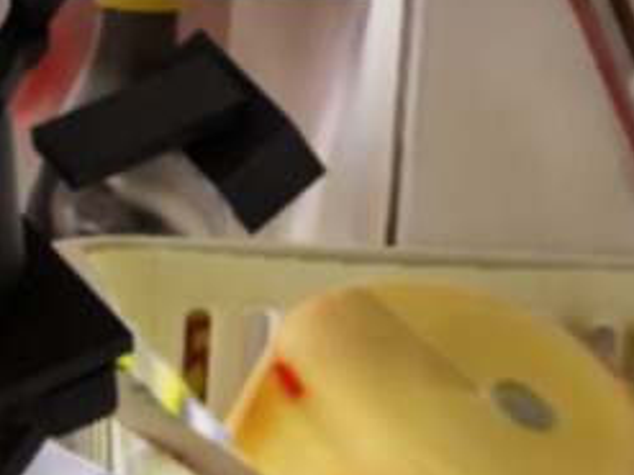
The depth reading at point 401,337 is 2.02 metres.
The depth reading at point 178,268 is 2.19 metres.
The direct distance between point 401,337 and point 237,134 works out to 0.44 metres.
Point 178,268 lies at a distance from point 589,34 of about 0.15 metres.
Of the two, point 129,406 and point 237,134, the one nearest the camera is point 237,134.
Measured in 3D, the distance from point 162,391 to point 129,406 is 0.06 metres.
